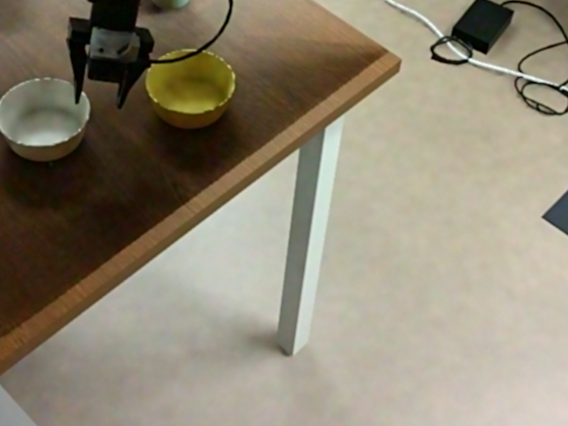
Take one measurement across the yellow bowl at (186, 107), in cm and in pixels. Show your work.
True size ≈ 11.6 cm
Opposite edges: (152, 102), (235, 80)
Apparent size = √((235 − 152)² + (102 − 80)²) = 86 px
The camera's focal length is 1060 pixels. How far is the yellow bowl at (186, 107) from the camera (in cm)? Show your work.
Distance = focal length × true size / apparent size = 1060 × 11.6 / 86 = 143.0 cm
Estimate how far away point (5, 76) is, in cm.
146.5
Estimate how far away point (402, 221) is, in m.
2.241
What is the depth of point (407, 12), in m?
2.719
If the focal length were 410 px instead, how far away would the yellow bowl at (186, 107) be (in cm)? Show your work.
Distance = focal length × true size / apparent size = 410 × 11.6 / 86 = 55.3 cm
